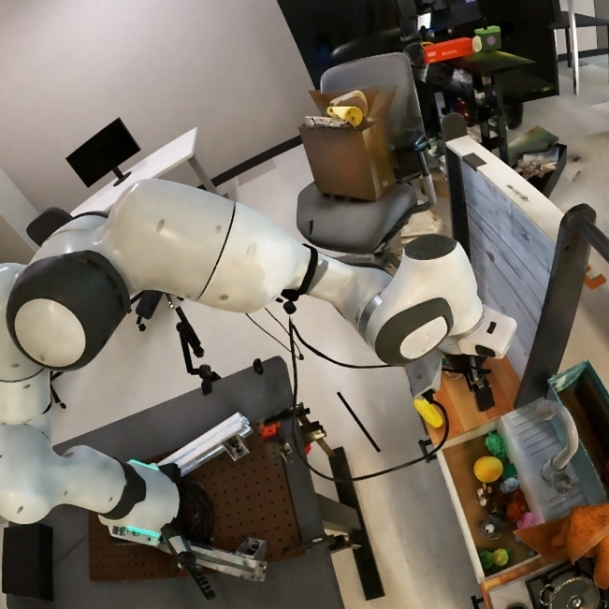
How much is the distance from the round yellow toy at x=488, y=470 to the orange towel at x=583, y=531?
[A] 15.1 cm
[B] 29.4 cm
B
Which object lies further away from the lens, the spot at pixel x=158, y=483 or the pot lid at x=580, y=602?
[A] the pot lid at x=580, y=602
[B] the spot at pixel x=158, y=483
B
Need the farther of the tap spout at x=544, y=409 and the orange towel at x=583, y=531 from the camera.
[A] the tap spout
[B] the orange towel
A
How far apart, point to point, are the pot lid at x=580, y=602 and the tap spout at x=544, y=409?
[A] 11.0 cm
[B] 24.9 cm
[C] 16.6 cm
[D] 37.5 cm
D
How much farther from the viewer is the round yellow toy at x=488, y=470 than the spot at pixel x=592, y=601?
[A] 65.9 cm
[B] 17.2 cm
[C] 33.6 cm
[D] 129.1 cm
C
